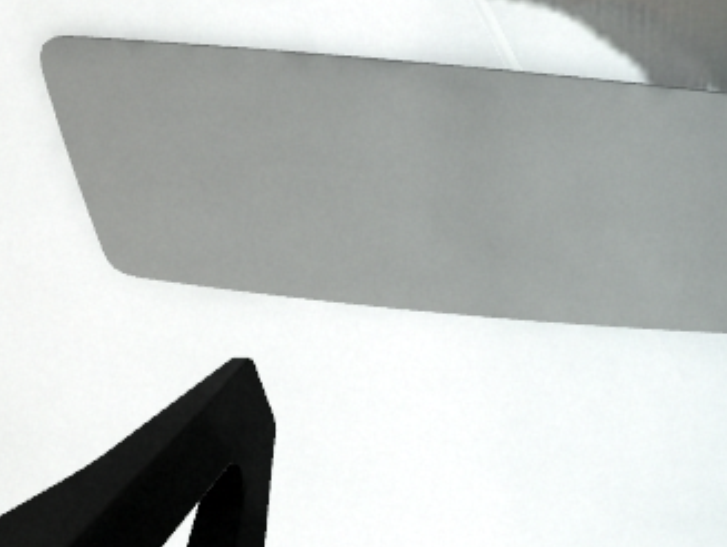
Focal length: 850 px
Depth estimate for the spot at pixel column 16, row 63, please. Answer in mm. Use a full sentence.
Along the camera's viewing axis, the spot at pixel column 16, row 63 is 222mm out.
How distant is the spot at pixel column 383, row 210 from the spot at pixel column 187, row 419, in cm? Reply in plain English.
Straight-line distance, the spot at pixel column 187, row 419 to the spot at pixel column 383, row 210: 13.4cm.
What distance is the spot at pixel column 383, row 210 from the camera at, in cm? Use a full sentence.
The z-distance from the camera to the spot at pixel column 383, row 210 is 22.6cm.
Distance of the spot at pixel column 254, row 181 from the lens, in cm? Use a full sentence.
Seen from the camera, the spot at pixel column 254, row 181 lies at a depth of 22.8cm.
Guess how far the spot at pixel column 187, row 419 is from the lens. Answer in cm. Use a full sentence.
Seen from the camera, the spot at pixel column 187, row 419 lies at a depth of 9.9cm.
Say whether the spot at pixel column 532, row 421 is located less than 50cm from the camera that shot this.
Yes.
